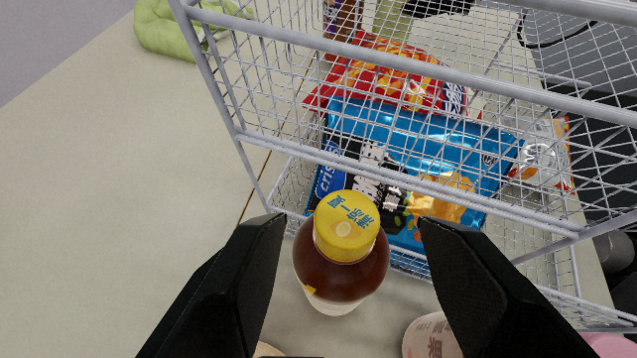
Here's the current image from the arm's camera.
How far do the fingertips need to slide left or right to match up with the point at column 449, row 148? Estimate: 8.7 cm right.
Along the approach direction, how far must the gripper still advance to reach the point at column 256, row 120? Roughly 27.9 cm.
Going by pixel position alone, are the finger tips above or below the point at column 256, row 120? In the 2D image, the finger tips are below the point at column 256, row 120.
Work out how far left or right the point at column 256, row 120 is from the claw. Should be 12.3 cm left.
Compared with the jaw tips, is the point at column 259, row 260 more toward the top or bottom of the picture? The point at column 259, row 260 is closer to the bottom edge than the jaw tips.
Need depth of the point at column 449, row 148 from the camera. Somewhere near 20.0 cm.
